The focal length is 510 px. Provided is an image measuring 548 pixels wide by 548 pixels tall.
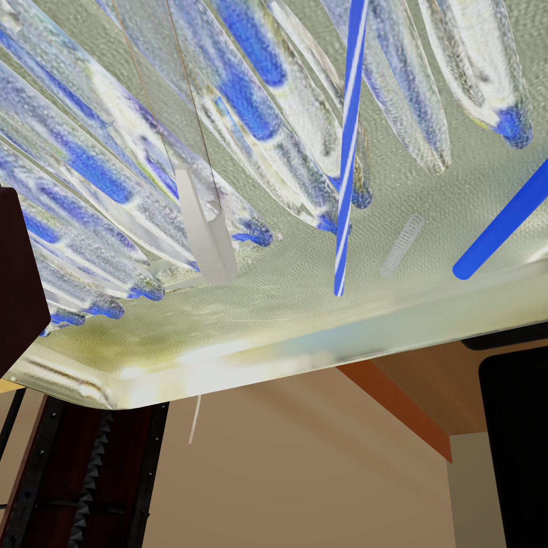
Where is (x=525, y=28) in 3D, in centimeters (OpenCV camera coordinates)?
(5.0, -4.9, 10.0)

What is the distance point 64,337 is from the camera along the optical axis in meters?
0.23

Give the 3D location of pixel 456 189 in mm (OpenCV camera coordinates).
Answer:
(50, -23, 138)

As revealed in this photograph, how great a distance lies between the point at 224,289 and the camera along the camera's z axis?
188mm

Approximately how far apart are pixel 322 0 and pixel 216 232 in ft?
0.20

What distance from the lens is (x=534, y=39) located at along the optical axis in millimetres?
102

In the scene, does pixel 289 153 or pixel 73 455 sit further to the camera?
pixel 73 455

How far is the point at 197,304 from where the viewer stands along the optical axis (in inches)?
7.83

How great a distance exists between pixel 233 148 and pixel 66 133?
1.44 inches

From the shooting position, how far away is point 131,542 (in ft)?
1.76

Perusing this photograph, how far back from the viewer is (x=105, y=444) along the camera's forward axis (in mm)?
570

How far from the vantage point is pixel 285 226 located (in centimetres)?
15.6

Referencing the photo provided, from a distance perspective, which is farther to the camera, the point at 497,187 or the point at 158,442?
the point at 158,442

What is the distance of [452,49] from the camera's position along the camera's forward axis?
91mm

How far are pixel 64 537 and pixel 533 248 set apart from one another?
1.850 feet

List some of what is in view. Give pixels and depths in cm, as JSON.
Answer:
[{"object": "blue-and-white striped rod", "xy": [358, 39], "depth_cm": 9.0}, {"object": "small grey spring", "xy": [418, 229], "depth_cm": 14.6}, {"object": "solid blue rod", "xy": [532, 198], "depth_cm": 12.9}]

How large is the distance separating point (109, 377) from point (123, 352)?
0.03 metres

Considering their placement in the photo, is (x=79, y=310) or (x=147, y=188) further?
(x=79, y=310)
